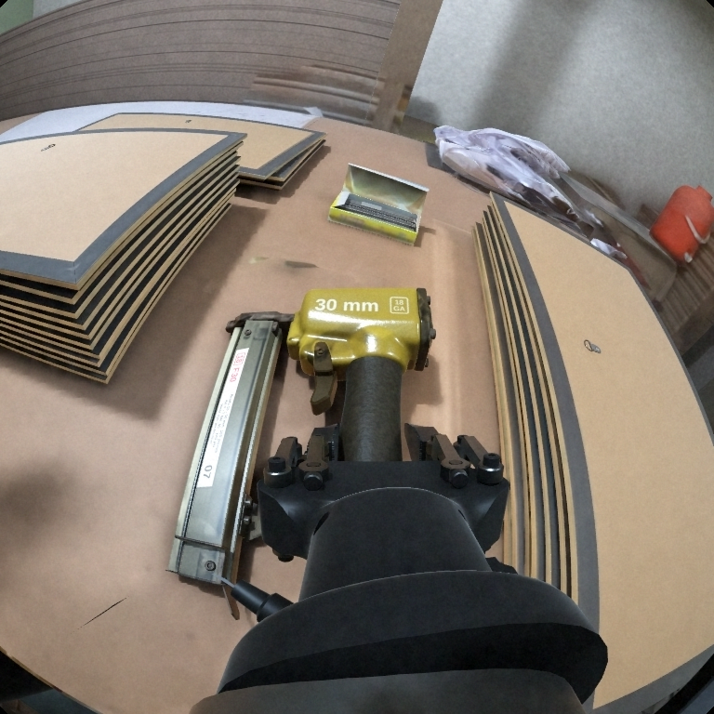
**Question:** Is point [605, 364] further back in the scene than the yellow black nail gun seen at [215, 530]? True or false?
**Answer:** true

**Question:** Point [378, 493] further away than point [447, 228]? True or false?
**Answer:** false

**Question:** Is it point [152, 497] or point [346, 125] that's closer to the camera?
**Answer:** point [152, 497]

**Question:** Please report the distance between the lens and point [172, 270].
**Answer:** 293 millimeters

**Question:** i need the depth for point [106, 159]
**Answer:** 251 millimeters

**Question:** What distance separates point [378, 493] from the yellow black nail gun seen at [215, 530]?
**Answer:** 130 millimeters

